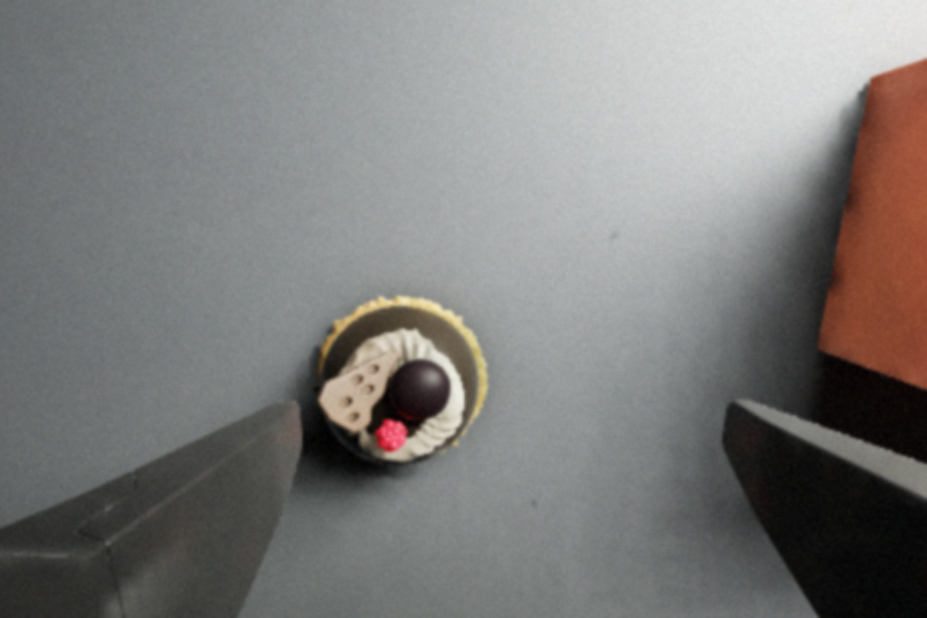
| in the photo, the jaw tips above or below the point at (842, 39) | below |
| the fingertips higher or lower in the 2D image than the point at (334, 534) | higher |
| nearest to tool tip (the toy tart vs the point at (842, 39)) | the toy tart |
